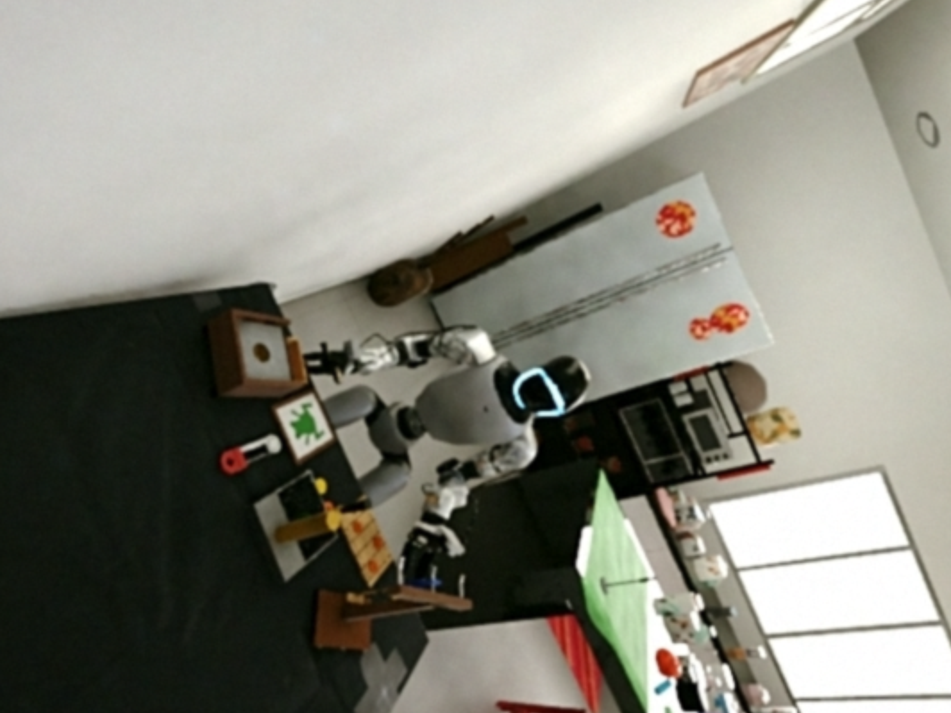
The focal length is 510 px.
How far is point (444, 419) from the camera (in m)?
1.315
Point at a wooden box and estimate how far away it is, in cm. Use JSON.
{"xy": [260, 379], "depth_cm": 91.7}
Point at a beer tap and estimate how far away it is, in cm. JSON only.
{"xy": [274, 533], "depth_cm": 89.9}
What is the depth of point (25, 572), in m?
0.614
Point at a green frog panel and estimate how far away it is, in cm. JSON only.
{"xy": [299, 422], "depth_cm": 107.5}
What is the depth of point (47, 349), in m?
0.724
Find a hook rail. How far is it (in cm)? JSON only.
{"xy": [340, 622], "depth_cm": 96.2}
